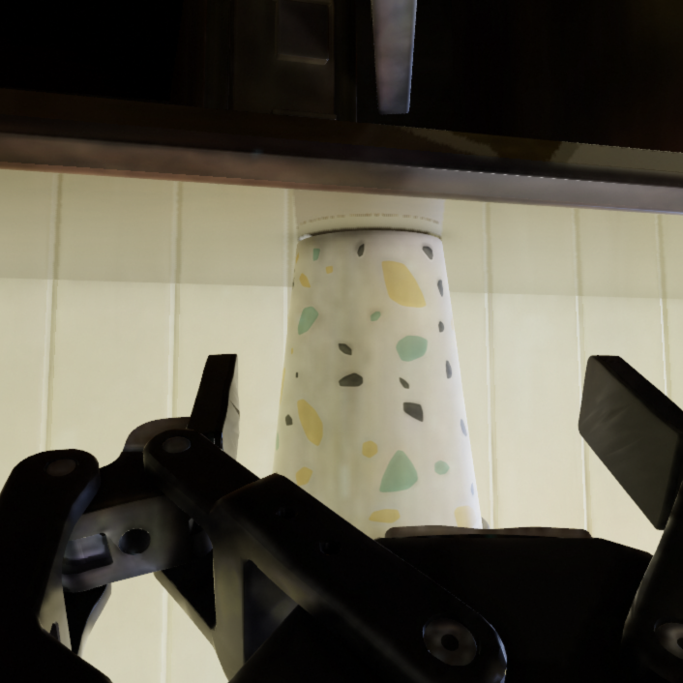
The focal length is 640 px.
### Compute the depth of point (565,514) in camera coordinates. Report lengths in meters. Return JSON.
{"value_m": 0.541}

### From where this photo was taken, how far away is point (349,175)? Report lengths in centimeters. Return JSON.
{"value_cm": 17.4}

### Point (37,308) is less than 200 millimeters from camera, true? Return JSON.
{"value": false}

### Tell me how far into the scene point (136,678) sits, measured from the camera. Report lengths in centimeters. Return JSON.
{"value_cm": 43.7}

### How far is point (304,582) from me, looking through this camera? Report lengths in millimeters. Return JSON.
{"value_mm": 80}

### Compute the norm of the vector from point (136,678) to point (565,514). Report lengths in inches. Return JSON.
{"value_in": 13.5}

